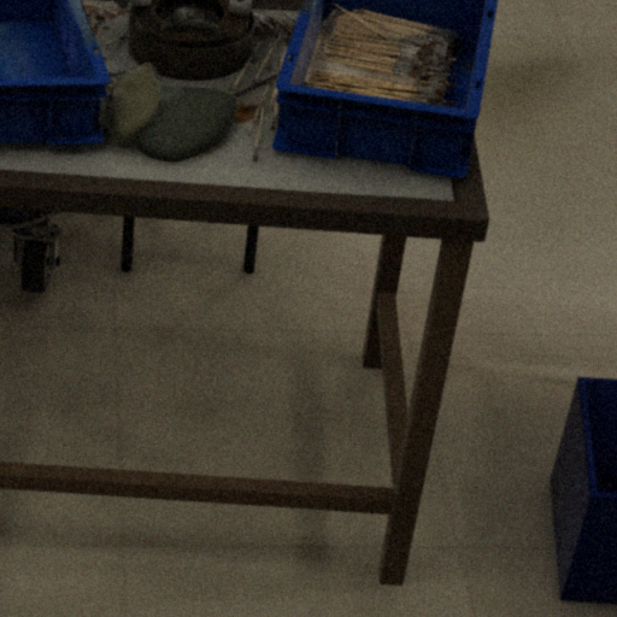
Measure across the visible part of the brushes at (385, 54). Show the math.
Actual size ≈ 22.4 cm
Edges: (315, 44), (452, 64)
Size in pixels = √((452 - 315)² + (64 - 44)²) = 138 px
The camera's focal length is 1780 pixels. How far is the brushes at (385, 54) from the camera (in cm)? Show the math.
Distance = focal length · actual size / size in pixels = 1780 · 22.4 / 138 = 288.9 cm
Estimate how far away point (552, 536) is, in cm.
320.7
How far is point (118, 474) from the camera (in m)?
2.998
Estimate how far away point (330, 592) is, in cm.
308.1
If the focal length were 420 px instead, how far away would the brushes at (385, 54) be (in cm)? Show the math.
Distance = focal length · actual size / size in pixels = 420 · 22.4 / 138 = 68.2 cm
